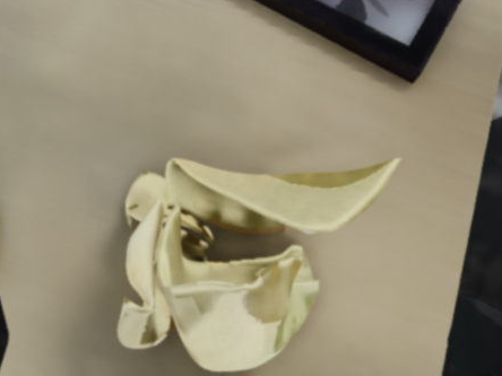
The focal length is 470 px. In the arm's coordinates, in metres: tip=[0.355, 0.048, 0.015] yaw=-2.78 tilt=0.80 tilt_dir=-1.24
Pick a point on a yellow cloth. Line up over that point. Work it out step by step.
Yellow cloth: at (262, 314)
Going straight down, the gripper lands at: (215, 321)
Gap right in the picture ≈ 0.018 m
Gap up in the picture ≈ 0.003 m
Picture right, in the arm's axes = (cos(yaw), sin(yaw)) = (cos(-2.78), sin(-2.78)) = (-0.935, -0.354)
Picture up, in the arm's axes = (-sin(yaw), cos(yaw)) = (0.354, -0.935)
Move = gap right · picture right + gap up · picture up = 0.018 · (-0.935, -0.354) + 0.003 · (0.354, -0.935) = (-0.016, -0.009) m
Target = tip + move = (0.355, 0.048) + (-0.016, -0.009) = (0.339, 0.039) m
Length of the move = √((-0.016)² + (-0.009)²) = 0.018 m
Lined up before the move (within 0.02 m)? 0.018 < 0.02, so yes
